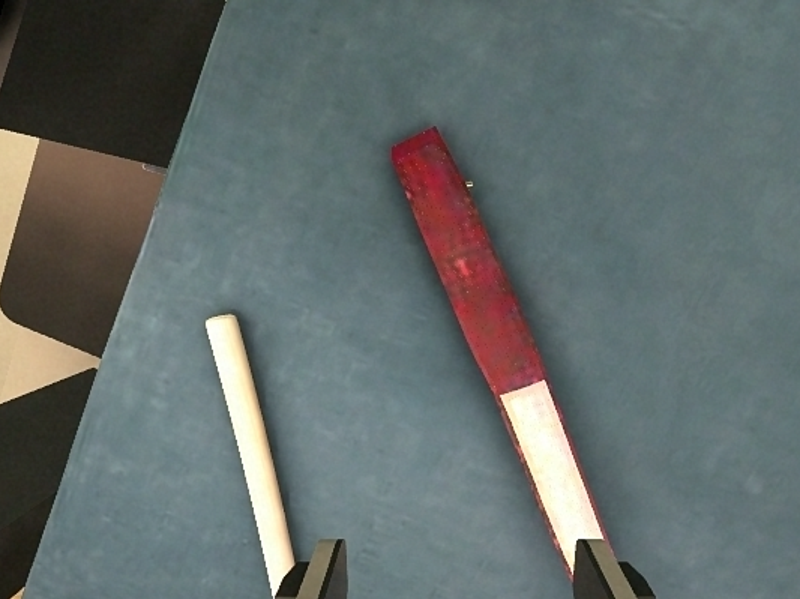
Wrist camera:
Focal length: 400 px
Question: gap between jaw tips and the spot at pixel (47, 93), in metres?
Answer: Measured from the fingertips, the spot at pixel (47, 93) is 0.313m away.

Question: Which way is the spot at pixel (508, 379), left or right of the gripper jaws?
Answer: With respect to the fingers, the spot at pixel (508, 379) is located on the right.

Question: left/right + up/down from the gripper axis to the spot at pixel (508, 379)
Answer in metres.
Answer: To center the spot at pixel (508, 379) on the tool axis, the gripper moves 0.030m right and 0.017m up.

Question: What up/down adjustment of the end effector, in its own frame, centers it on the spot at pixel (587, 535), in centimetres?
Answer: The up/down offset of the spot at pixel (587, 535) from the tool axis, in the tool frame, is 6.4cm down.

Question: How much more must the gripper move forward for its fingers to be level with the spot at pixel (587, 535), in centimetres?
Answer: The approach depth from the fingertips to the spot at pixel (587, 535) is about 8.4cm.

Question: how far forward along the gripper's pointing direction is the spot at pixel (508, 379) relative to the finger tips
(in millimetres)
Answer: To be level with the spot at pixel (508, 379), the gripper must still advance 98mm.

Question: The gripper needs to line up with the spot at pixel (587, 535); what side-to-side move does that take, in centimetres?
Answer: The left/right gap between the gripper fingers and the spot at pixel (587, 535) measures 7.2cm right.

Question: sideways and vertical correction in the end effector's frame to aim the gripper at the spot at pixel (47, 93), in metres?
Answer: In the tool frame, pointing the fingers straight at the spot at pixel (47, 93) calls for a shift of 0.224m left and 0.167m up.

